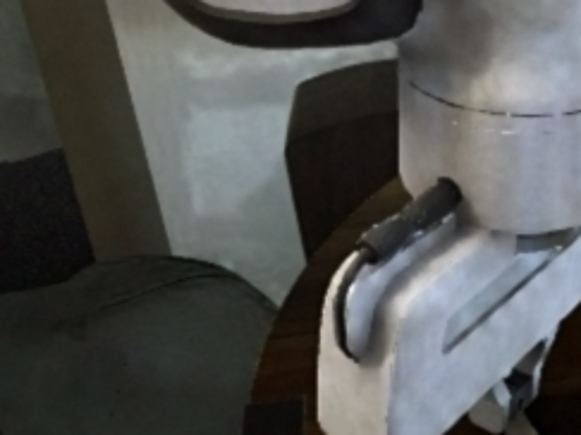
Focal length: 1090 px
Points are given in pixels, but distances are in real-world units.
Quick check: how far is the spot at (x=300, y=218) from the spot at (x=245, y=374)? 0.25 meters
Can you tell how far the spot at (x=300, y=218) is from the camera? 1.69 meters
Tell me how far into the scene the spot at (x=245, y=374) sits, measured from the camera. 1.67 meters
